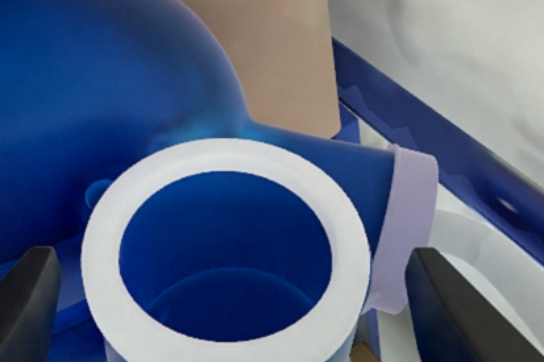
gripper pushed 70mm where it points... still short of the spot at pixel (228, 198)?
No
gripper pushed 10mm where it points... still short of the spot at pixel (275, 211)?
Yes
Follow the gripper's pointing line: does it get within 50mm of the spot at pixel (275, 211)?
Yes
